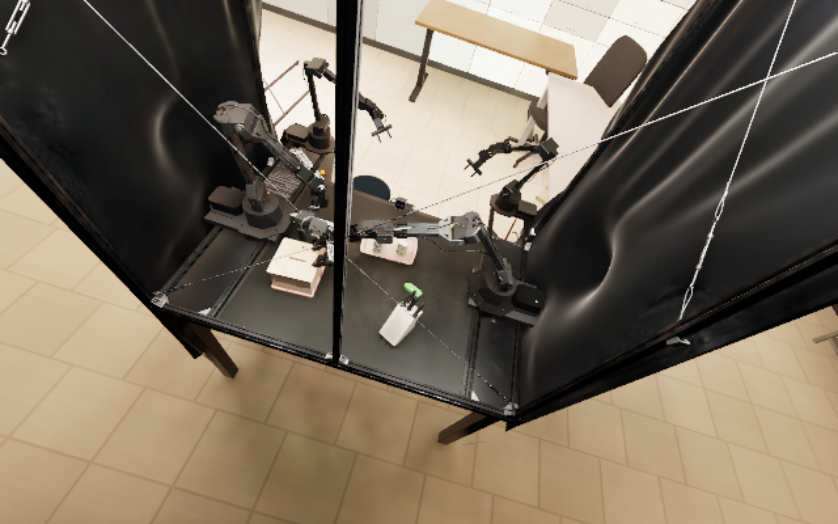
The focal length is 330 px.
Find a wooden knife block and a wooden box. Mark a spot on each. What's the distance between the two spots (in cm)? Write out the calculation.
Wooden knife block: at (398, 317), depth: about 108.3 cm
Wooden box: at (303, 283), depth: about 111.1 cm
Difference across the image: about 33.9 cm
Depth difference = 111.1 - 108.3 = 2.8 cm
Total distance = sqrt(difference across the image^2 + depth difference^2) = sqrt(33.9^2 + 2.8^2) = 34.0 cm
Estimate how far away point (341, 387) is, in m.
1.739
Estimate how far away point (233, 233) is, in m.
1.252
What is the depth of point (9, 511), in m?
1.247
